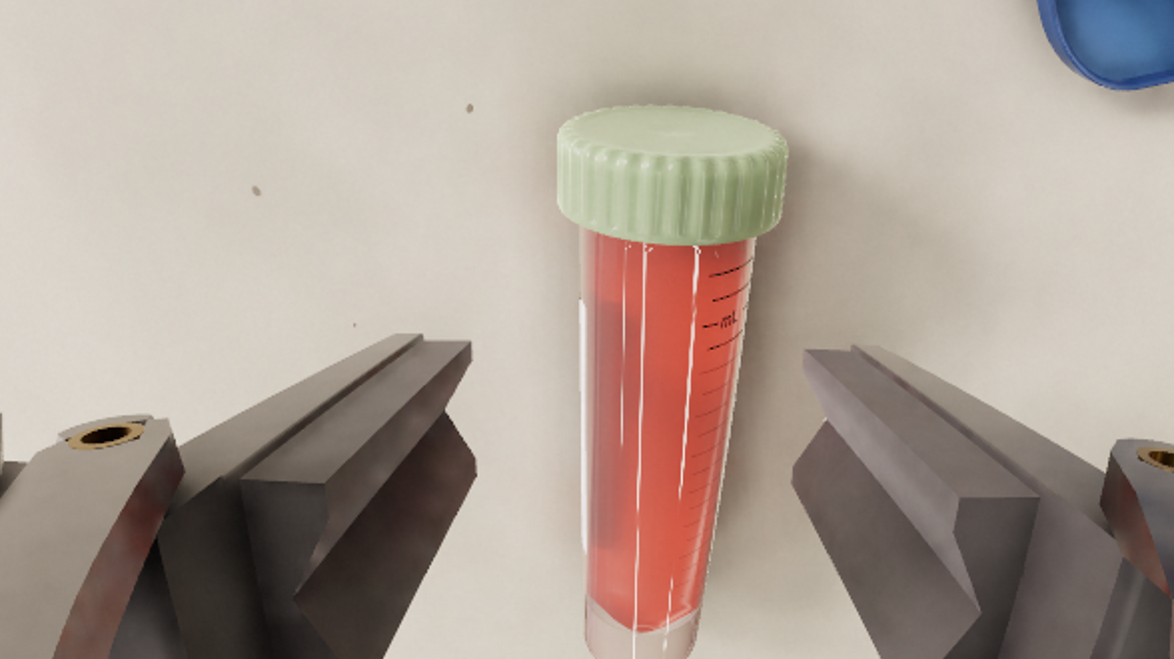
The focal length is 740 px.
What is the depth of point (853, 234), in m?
0.128
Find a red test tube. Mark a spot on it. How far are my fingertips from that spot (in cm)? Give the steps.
Where the fingertips would meet: pixel (636, 409), depth ≈ 11.0 cm
Red test tube: pixel (685, 366), depth ≈ 11.2 cm
Forward = object depth - fingertip depth = 11.2 - 11.0 = 0.2 cm
Right of the fingertips ≈ 0.8 cm
Down from the fingertips ≈ -0.7 cm
Total distance = √(forward² + right² + down²) = √(0.2² + 0.8² + (-0.7)²) = 1.1 cm
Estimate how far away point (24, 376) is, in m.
0.153
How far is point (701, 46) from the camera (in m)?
0.110
